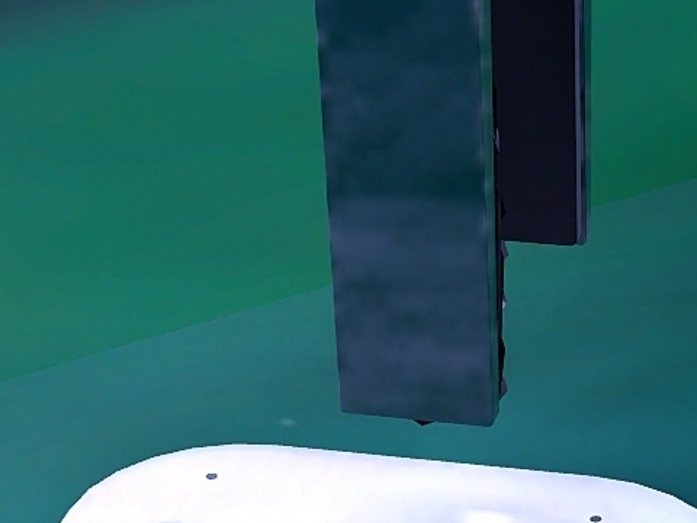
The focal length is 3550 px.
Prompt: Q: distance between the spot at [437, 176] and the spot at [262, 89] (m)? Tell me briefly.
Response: Roughly 0.219 m in a straight line.

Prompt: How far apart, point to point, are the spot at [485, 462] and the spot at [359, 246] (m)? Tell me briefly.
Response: Around 0.087 m, point to point.

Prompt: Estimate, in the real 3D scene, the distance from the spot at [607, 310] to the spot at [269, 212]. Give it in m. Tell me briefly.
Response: They're about 0.069 m apart.

